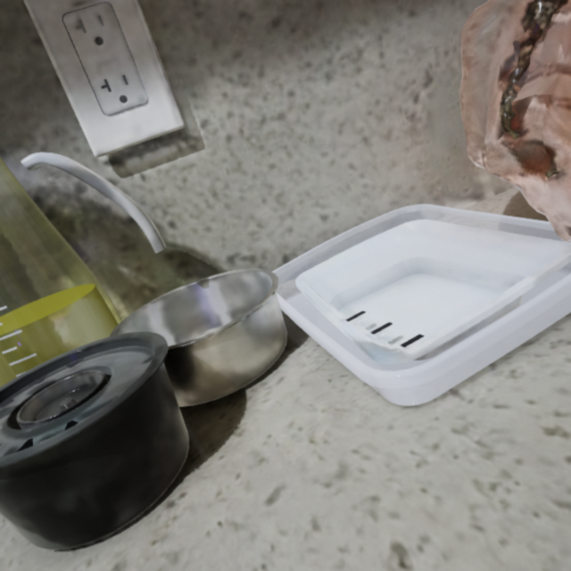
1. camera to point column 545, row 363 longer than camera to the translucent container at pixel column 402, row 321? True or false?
False
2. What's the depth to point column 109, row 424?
~7 inches
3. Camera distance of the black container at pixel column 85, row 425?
~7 inches
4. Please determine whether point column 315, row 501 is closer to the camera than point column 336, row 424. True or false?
True
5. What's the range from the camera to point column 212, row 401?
~10 inches
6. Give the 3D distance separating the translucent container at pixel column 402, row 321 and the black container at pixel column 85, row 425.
~7 inches
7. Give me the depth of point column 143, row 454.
~7 inches
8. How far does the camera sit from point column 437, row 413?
~8 inches
